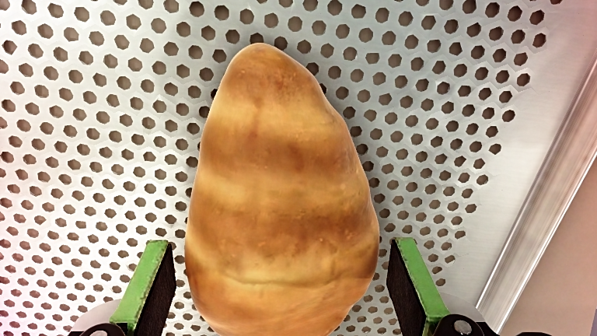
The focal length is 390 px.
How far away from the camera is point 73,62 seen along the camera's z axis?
0.133m

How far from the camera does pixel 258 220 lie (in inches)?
4.59

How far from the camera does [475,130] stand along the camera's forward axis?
0.153 metres

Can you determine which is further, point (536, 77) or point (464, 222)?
point (464, 222)

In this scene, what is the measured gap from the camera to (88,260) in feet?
0.562

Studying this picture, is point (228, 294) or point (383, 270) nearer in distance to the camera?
point (228, 294)

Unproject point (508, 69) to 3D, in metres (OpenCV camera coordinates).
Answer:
(0.076, -0.035, 0.140)

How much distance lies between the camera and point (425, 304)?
11.6 centimetres

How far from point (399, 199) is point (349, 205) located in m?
0.044

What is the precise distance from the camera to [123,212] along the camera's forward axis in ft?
0.527

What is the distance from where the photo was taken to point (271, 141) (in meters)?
0.110

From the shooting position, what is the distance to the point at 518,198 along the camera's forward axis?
166 millimetres

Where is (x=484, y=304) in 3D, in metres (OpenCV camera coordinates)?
(0.091, 0.066, 0.190)

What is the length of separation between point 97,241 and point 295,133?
112 millimetres

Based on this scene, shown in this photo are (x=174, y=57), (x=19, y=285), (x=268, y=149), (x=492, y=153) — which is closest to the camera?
(x=268, y=149)

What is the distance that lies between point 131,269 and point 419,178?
133 mm

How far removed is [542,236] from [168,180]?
0.155 meters
